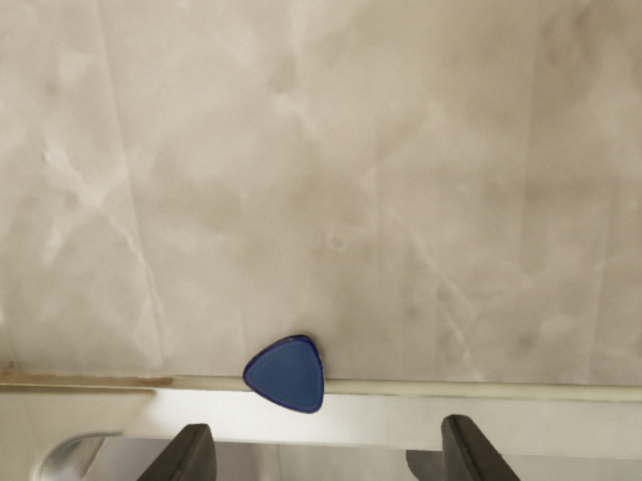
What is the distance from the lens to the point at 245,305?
6.09 inches

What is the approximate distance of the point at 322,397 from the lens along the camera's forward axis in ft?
0.524

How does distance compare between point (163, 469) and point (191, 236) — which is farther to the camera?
point (191, 236)

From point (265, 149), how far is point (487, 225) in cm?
7.0

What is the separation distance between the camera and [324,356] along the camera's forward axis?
0.515ft

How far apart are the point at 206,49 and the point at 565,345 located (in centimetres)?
14.1

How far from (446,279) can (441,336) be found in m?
0.020

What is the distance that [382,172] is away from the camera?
13.6cm

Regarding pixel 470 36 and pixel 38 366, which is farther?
pixel 38 366

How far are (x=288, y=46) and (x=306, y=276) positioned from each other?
2.70 inches

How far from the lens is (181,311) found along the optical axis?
0.520 ft

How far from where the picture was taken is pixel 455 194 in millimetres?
135

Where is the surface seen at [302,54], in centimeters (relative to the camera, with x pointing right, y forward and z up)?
(-0.5, 12.8, 5.2)

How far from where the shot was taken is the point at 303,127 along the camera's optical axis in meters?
0.135

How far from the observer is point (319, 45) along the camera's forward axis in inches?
5.01

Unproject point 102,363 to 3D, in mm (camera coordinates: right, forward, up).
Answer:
(-80, 169, -45)
